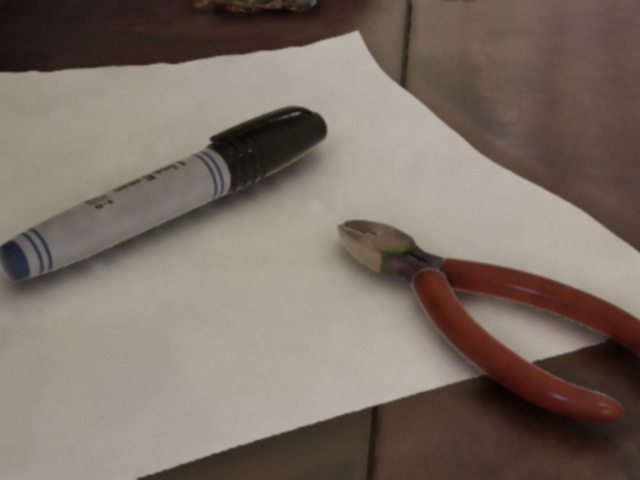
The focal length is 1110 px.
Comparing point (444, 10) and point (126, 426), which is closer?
point (126, 426)

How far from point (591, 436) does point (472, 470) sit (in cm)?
3.5

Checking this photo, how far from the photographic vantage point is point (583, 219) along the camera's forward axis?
386 millimetres

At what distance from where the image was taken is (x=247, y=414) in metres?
0.295

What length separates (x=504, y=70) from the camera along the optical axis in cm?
51.1

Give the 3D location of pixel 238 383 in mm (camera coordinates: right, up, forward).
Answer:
(-23, -40, 307)

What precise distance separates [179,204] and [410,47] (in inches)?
7.79

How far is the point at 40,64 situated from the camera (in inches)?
20.69

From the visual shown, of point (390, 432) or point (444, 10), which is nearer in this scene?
point (390, 432)

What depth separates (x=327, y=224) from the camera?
0.384m

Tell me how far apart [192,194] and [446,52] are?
19.5 cm

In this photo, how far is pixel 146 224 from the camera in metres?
0.372

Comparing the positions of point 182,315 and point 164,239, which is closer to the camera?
point 182,315

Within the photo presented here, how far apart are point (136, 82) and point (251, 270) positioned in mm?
174

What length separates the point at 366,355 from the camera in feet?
1.039

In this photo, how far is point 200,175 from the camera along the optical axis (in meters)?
0.384

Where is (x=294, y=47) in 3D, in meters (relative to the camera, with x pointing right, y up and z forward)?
(-0.012, 0.092, 0.530)

